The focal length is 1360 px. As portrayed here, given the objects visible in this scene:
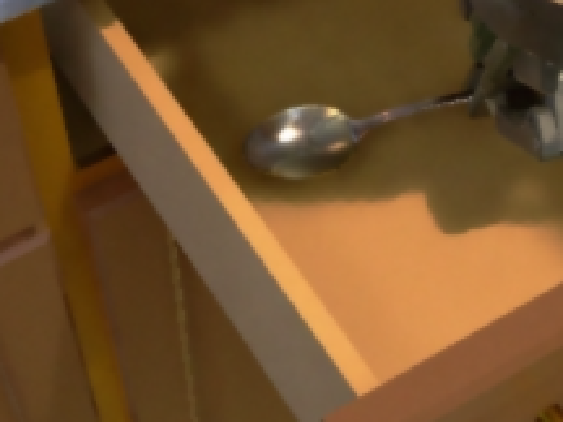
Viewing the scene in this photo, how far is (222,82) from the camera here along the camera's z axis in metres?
0.715

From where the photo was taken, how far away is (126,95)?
24.71 inches

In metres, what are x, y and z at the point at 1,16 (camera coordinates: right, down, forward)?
(-0.109, -0.076, 0.533)

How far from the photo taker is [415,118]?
0.702m

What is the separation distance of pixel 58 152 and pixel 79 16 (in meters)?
0.080

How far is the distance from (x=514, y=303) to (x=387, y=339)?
0.064m

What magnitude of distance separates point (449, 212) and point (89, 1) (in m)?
0.201

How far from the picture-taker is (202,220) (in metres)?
0.609

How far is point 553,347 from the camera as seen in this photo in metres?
0.496

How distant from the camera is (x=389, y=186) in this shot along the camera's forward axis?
680mm

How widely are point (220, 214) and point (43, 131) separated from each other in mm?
135

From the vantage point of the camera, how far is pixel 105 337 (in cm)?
85.8

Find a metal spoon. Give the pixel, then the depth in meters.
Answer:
(277, 141), 0.677 meters

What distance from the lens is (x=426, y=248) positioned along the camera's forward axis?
660 mm

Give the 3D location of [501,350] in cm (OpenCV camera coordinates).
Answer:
(8.0, 5.0, 49.1)
